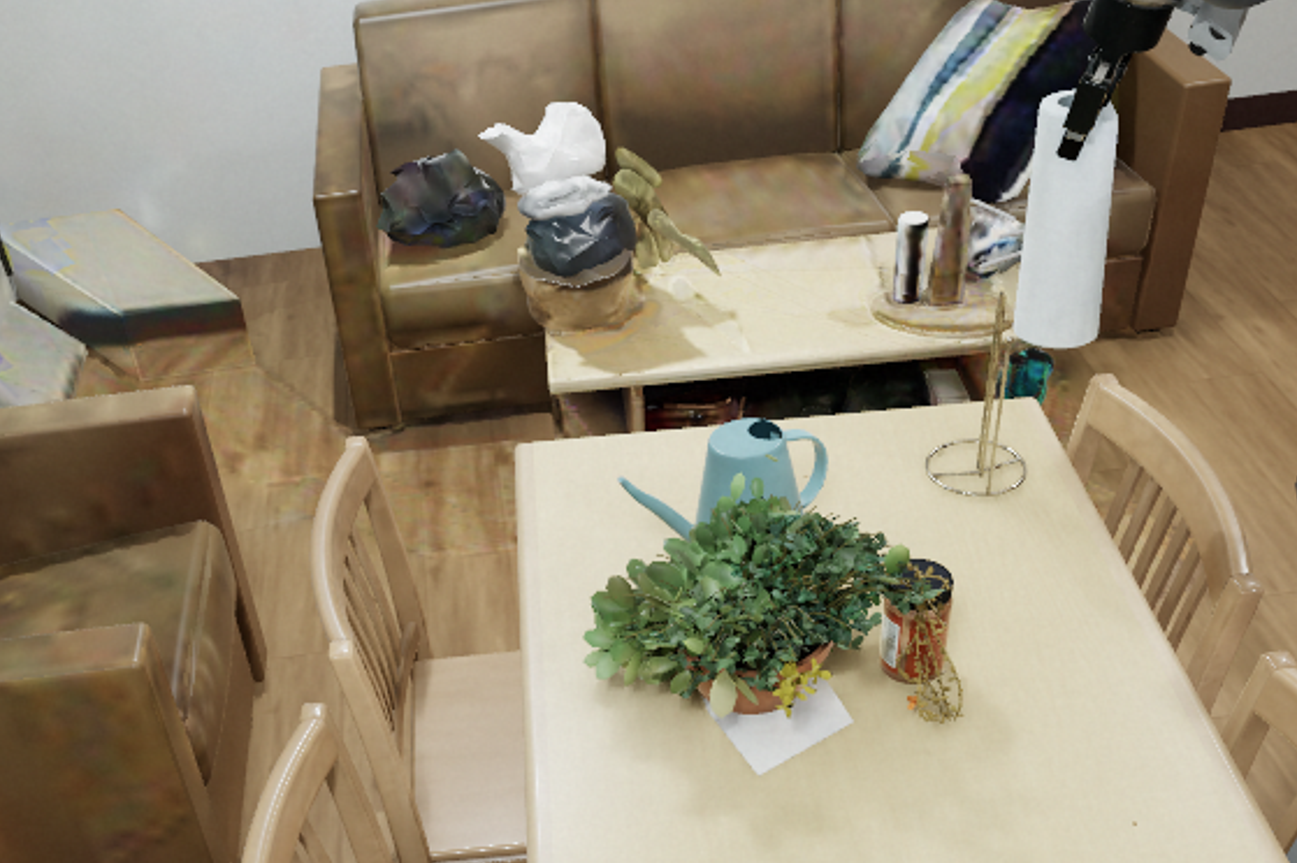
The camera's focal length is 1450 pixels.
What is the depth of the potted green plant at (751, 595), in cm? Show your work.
True size ≈ 35.4 cm
Edges: (608, 591), (930, 601)
Size in pixels = √((930 − 608)² + (601 − 591)²) = 322 px
Depth = focal length × true size / size in pixels = 1450 × 35.4 / 322 = 159.4 cm
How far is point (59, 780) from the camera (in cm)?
211.5
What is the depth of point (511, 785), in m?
2.037
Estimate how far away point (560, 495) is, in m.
2.046
